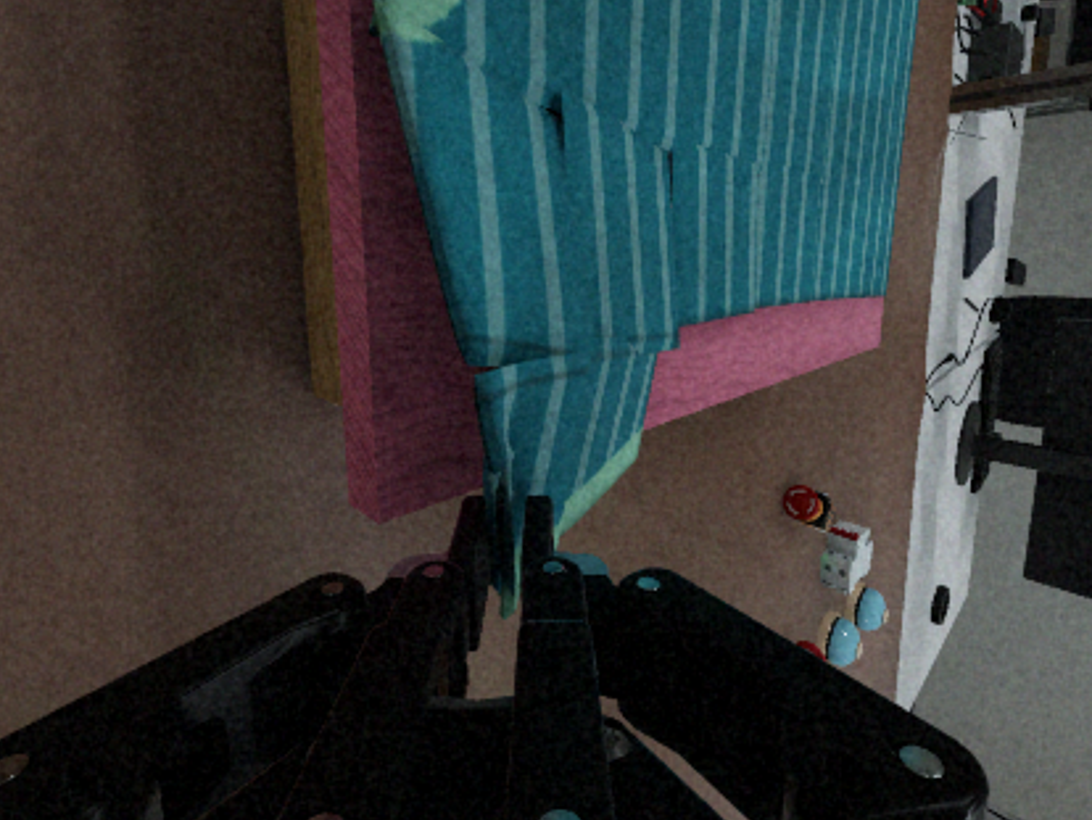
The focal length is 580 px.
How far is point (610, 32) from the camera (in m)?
0.209
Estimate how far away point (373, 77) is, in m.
0.158
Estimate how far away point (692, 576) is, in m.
0.510
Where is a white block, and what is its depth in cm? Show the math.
Position in the image: (845, 562)
Opposite edges: (836, 590), (857, 525)
Apparent span = sqrt((857 - 836)^2 + (590 - 525)^2) = 68 px
Actual span: about 8.6 cm
Distance = focal length * actual span / apparent span = 580 * 8.6 / 68 = 73.4 cm
